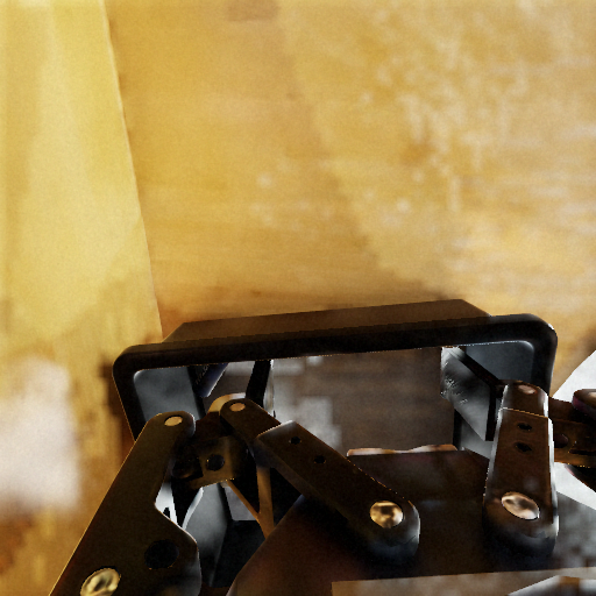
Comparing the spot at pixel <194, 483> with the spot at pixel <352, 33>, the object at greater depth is the spot at pixel <352, 33>.
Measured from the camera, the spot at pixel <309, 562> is 6.2 cm away.
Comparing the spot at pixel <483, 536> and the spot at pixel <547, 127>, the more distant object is the spot at pixel <547, 127>.
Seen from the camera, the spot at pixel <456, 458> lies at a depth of 8.7 cm.
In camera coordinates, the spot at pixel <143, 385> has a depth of 14.9 cm.
